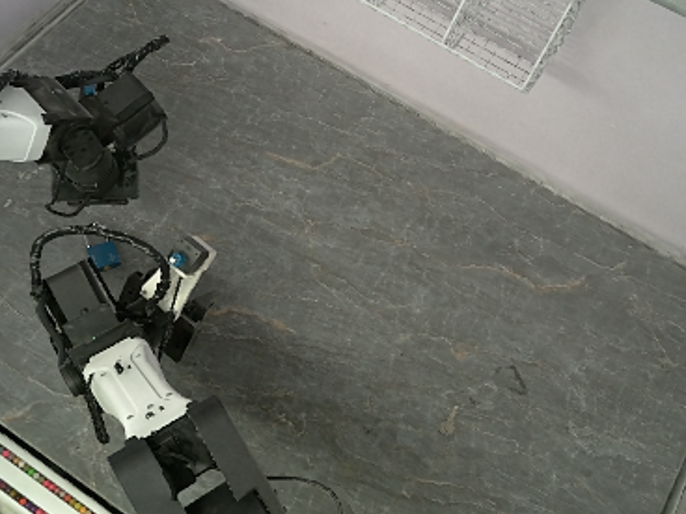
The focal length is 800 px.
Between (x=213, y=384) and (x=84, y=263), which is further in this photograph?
(x=213, y=384)

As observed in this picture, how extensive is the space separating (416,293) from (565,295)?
211 mm

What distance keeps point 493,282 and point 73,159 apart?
58.0 centimetres

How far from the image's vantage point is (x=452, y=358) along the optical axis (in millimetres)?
1048

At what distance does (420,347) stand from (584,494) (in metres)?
0.272

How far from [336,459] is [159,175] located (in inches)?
18.64

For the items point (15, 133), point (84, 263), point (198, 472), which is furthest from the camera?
point (84, 263)

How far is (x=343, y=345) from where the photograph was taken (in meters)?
1.042

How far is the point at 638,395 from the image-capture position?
104.9 centimetres

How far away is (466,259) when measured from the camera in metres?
1.120

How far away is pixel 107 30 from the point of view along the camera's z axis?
125.4 centimetres

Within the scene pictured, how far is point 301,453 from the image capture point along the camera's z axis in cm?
97.1

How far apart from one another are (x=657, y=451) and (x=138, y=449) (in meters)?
0.716

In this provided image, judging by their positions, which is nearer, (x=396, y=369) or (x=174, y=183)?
(x=396, y=369)

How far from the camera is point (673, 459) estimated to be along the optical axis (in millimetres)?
1013

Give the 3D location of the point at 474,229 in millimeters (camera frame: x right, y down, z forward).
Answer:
(189, -39, 1145)

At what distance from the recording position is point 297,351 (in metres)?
1.033

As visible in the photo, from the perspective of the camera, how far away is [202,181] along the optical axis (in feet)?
3.741

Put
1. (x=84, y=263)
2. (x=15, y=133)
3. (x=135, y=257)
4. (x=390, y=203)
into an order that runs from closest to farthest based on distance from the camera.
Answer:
(x=15, y=133) → (x=84, y=263) → (x=135, y=257) → (x=390, y=203)

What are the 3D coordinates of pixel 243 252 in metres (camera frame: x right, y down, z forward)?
(-0.137, -0.006, 1.093)

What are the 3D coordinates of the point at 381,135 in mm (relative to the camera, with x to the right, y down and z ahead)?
(58, -185, 1208)

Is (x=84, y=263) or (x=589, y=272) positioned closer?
(x=84, y=263)

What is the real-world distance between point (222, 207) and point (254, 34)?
12.87 inches
